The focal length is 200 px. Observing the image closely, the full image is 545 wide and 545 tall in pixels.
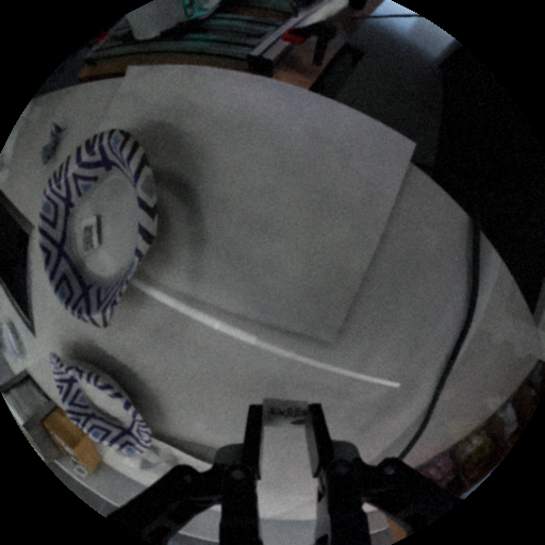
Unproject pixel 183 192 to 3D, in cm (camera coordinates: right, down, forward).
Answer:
(-6.4, -5.8, 13.0)

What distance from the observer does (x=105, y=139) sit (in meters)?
0.086

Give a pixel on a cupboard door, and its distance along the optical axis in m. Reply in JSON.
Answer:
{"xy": [452, 130], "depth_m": 0.680}

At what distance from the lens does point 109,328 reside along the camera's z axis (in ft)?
0.493

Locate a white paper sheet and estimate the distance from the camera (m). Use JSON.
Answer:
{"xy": [236, 233], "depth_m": 0.136}

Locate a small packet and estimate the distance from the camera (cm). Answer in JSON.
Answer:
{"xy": [91, 230], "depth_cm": 12.5}

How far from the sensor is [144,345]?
152 millimetres

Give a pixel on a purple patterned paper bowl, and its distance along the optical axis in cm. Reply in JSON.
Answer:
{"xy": [114, 416], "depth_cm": 16.4}

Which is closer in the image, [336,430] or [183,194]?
[183,194]

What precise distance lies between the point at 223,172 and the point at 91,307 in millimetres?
146

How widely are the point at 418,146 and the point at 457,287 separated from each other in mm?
1324

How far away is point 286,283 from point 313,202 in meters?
0.059

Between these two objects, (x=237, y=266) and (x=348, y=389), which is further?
(x=348, y=389)

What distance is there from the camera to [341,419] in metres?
0.169

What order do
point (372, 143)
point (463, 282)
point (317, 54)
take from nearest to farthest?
point (372, 143), point (463, 282), point (317, 54)

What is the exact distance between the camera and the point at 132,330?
0.492 ft

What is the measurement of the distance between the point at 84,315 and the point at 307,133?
21.6 centimetres

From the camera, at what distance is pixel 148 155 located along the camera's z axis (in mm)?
123

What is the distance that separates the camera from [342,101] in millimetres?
848

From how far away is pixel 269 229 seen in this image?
0.136 meters

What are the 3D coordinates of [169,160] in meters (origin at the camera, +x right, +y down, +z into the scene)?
(-0.078, -0.085, 0.125)
